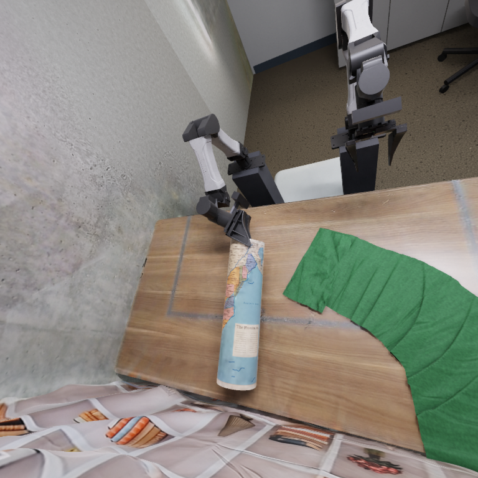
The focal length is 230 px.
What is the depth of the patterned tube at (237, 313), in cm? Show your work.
Physical size ≈ 11.9 cm
Edge pixels: (223, 312), (260, 316)
Apparent size = √((260 − 223)² + (316 − 312)²) = 37 px
Depth = focal length × physical size / apparent size = 230 × 11.9 / 37 = 74.0 cm
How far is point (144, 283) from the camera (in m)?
1.133
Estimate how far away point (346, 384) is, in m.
0.654
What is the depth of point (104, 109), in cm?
104.9
